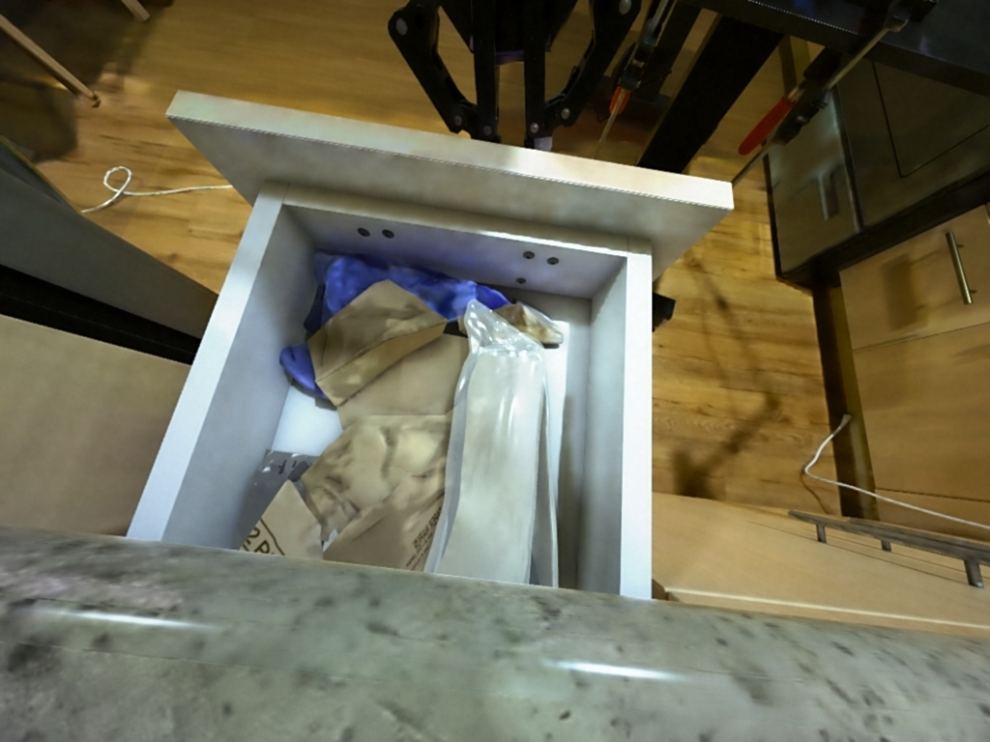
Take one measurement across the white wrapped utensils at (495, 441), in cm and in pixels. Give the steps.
Physical span ~ 5.3 cm
Opposite edges: (450, 435), (538, 448)
Span in the image = sqrt((538 - 450)**2 + (448 - 435)**2) = 89 px
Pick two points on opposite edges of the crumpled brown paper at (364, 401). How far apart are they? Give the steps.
Physical span ~ 11.1 cm
Opposite edges: (312, 336), (420, 471)
Span in the image = sqrt((420 - 312)**2 + (471 - 336)**2) = 173 px
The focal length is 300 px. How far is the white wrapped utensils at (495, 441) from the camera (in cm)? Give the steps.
Depth = focal length * physical span / span in the image = 300 * 5.3 / 89 = 17.9 cm
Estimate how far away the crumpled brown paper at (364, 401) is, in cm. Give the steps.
Depth = focal length * physical span / span in the image = 300 * 11.1 / 173 = 19.2 cm
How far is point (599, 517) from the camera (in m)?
0.174
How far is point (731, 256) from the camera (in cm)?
113.2
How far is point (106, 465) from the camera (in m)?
0.150
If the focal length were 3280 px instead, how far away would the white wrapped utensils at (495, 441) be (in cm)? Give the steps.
Depth = focal length * physical span / span in the image = 3280 * 5.3 / 89 = 195.3 cm
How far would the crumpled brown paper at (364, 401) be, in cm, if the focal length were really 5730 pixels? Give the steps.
Depth = focal length * physical span / span in the image = 5730 * 11.1 / 173 = 367.6 cm
